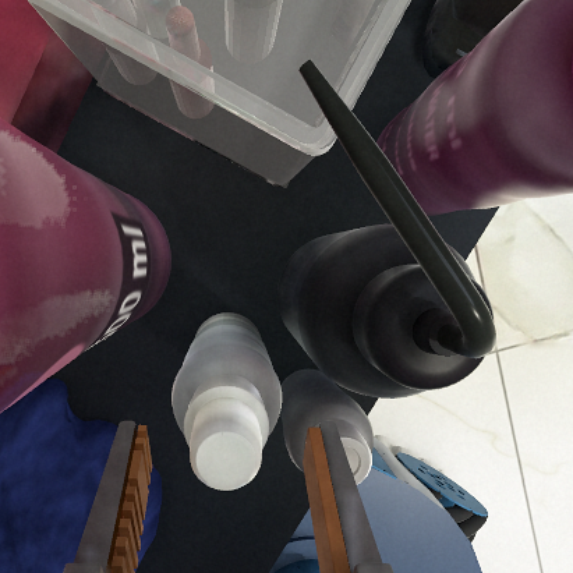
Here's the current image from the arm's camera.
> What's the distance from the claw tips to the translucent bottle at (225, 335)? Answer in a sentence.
Measured from the fingertips, the translucent bottle at (225, 335) is 5.4 centimeters away.
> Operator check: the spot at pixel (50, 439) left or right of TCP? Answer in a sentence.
To center on the spot at pixel (50, 439), the arm must translate left.
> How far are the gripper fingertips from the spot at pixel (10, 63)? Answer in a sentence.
Right now, the spot at pixel (10, 63) is 16.0 centimeters from the gripper tips.
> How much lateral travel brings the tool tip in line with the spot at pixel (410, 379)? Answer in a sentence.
Relative to the jaws, the side-to-side position of the spot at pixel (410, 379) is 4.8 centimeters right.
